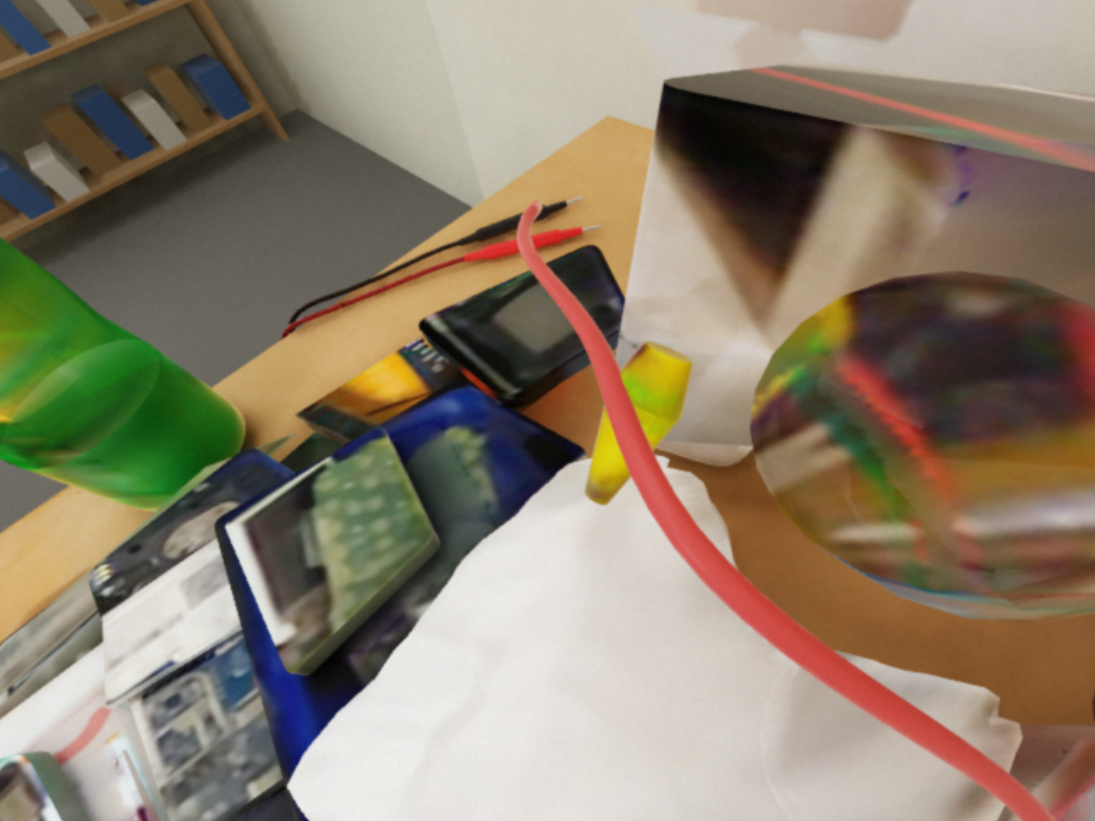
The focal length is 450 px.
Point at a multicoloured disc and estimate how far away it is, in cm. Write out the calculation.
Pixel: (1035, 416)
Opposite edges: (891, 592), (1084, 303)
Apparent size = √((1084 − 891)² + (592 − 303)²) = 348 px
Actual size ≈ 4.7 cm
Depth = focal length × actual size / apparent size = 450 × 4.7 / 348 = 6.1 cm
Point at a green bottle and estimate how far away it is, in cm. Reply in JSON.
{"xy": [13, 352], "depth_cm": 15.0}
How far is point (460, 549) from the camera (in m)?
0.153
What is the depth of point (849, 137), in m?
0.081
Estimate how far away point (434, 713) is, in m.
0.119
